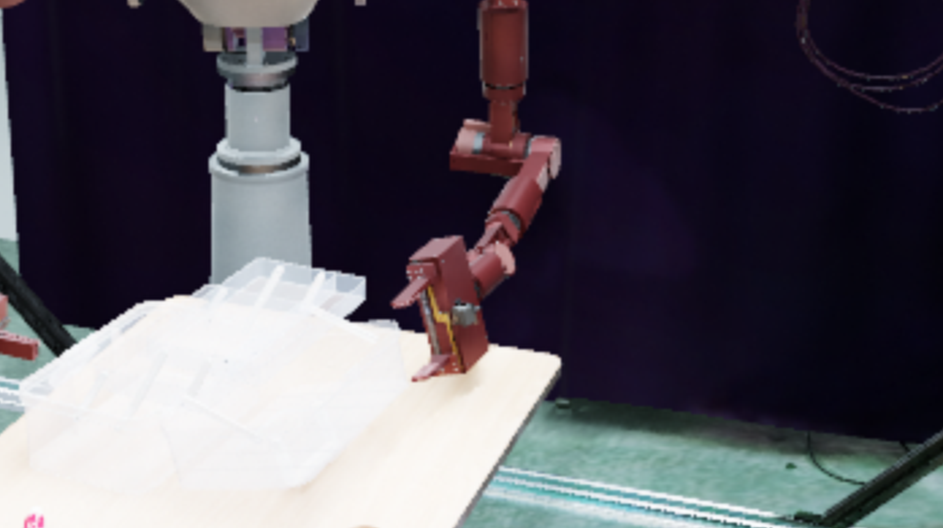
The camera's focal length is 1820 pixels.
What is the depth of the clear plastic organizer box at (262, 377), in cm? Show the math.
Physical span ≈ 48.1 cm
Opposite edges: (30, 466), (398, 326)
Apparent span = √((398 − 30)² + (466 − 326)²) = 394 px
Depth = focal length × physical span ÷ apparent span = 1820 × 48.1 ÷ 394 = 222.2 cm
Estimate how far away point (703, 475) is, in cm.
339.2
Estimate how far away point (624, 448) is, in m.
3.503
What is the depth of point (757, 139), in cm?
335.3
